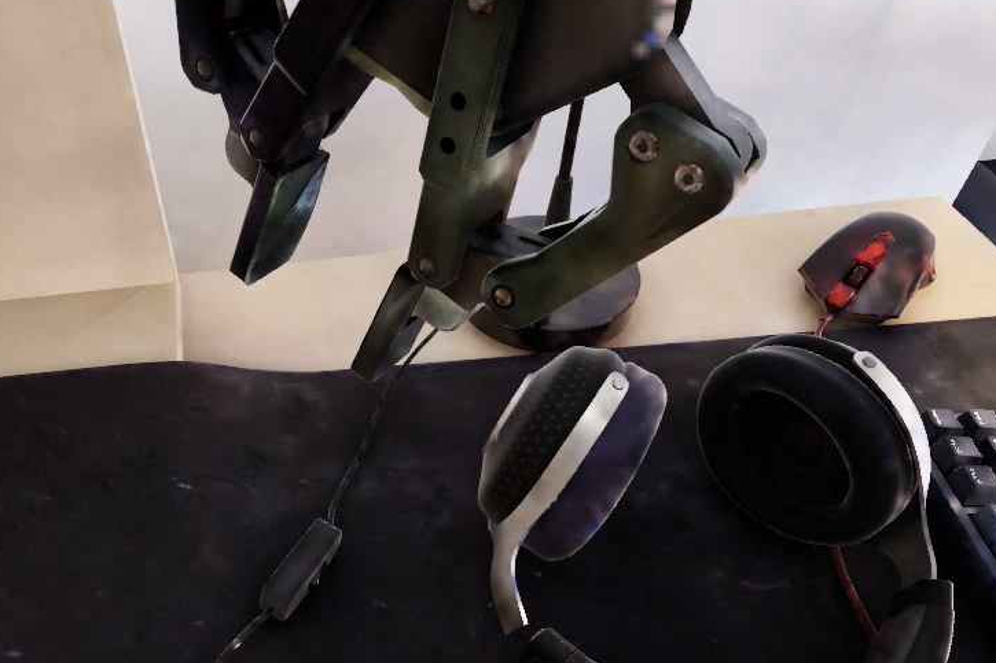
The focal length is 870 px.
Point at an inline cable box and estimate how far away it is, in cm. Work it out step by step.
Position in the image: (305, 557)
Opposite edges: (273, 609), (337, 528)
Span in pixels = √((337 - 273)² + (609 - 528)²) = 103 px
True span ≈ 4.9 cm
Depth = focal length · true span / span in pixels = 870 · 4.9 / 103 = 41.4 cm
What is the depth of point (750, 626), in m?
0.410
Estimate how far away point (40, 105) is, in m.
0.451
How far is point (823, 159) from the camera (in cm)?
103.1
